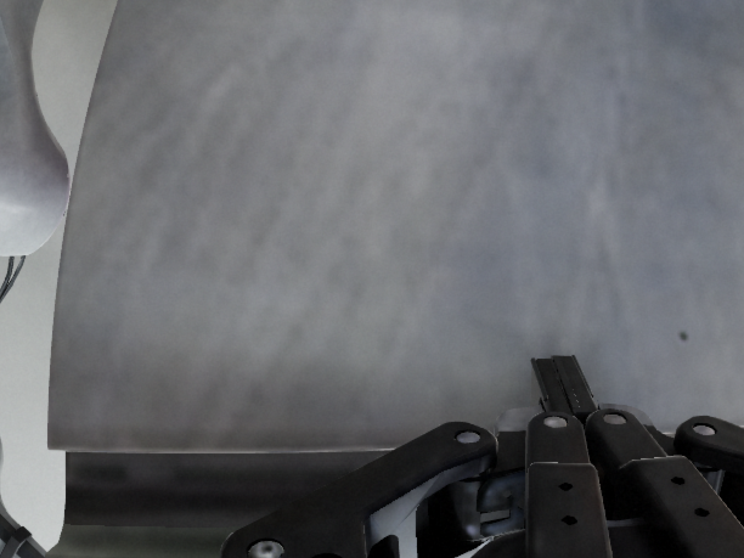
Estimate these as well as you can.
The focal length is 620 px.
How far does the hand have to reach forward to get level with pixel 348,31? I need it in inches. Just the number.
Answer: 2.5
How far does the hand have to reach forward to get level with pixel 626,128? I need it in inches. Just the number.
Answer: 3.1
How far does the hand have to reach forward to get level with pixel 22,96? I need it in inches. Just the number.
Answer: 9.0
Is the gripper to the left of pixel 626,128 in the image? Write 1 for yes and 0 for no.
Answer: 1
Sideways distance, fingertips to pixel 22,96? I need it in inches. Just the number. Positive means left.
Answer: 13.3
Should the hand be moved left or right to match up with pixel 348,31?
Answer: left
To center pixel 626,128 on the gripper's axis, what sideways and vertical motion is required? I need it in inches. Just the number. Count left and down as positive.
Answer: [-1.5, -2.8]
